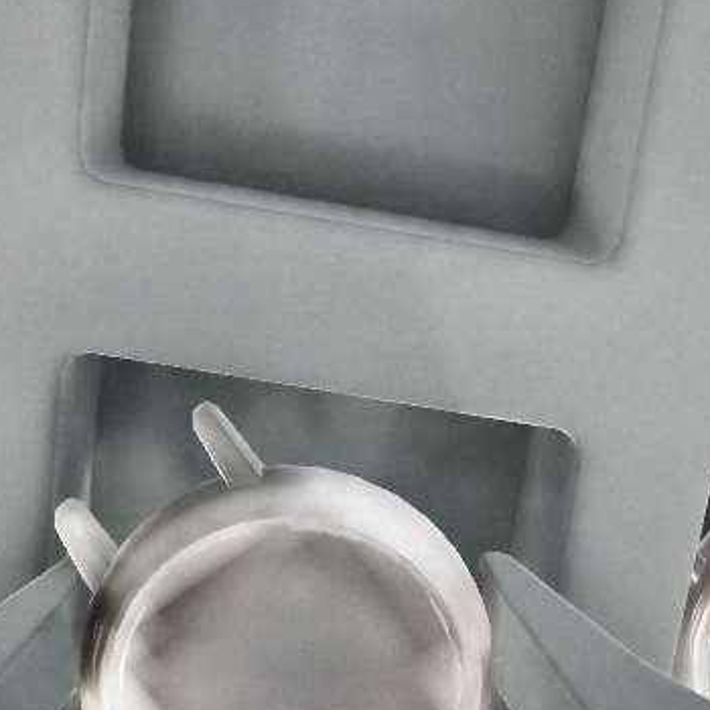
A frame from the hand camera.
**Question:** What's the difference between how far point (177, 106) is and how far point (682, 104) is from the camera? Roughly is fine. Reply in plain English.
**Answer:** The additional distance from the camera to point (177, 106), beyond point (682, 104), is 2 cm.

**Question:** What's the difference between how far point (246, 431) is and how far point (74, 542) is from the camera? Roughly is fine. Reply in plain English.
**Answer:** The additional distance from the camera to point (246, 431), beyond point (74, 542), is 3 cm.

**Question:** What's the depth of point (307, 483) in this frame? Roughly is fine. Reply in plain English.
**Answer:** The image puts point (307, 483) at a depth of 11 cm.

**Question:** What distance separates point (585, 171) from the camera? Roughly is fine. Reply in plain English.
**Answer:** Point (585, 171) is at a depth of 13 cm.

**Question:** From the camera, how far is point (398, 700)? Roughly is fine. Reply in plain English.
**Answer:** The distance between the camera and point (398, 700) comes out to 11 cm.

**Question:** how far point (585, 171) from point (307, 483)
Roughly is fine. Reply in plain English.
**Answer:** The 3D distance between point (585, 171) and point (307, 483) comes to 5 cm.

